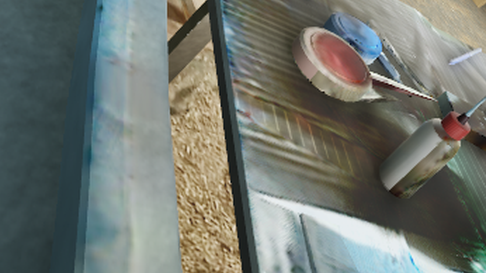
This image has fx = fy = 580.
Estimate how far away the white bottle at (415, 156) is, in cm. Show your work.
True size ≈ 3.8 cm
Edges: (402, 143), (433, 174)
Apparent size = √((433 - 402)² + (174 - 143)²) = 44 px
Distance from the camera = focal length · true size / apparent size = 580 · 3.8 / 44 = 50.1 cm
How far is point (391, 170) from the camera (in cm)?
52.5
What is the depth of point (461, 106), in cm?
74.2
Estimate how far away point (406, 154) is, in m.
0.52
